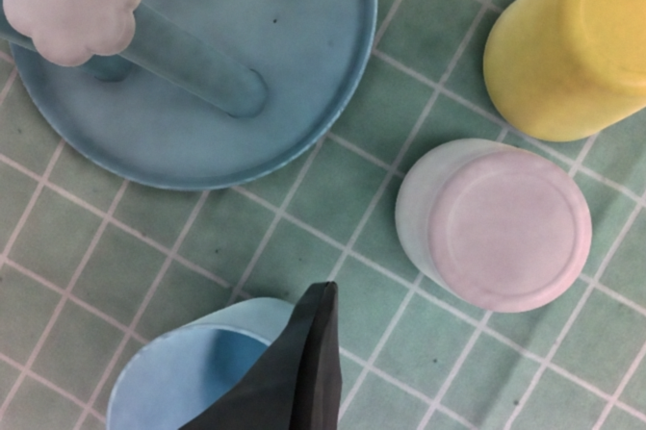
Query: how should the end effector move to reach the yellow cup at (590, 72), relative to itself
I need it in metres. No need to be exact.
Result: Right by 0.03m / up by 0.04m / forward by 0.07m
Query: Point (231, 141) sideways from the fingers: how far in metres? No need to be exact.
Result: Left by 0.11m
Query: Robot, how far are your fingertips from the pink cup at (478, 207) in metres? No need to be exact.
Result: 0.05m
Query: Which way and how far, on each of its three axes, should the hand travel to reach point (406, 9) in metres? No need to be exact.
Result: Left by 0.02m / up by 0.06m / forward by 0.16m
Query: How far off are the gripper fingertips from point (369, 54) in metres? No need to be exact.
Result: 0.16m
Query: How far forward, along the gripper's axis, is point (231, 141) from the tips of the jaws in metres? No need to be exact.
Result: 0.14m
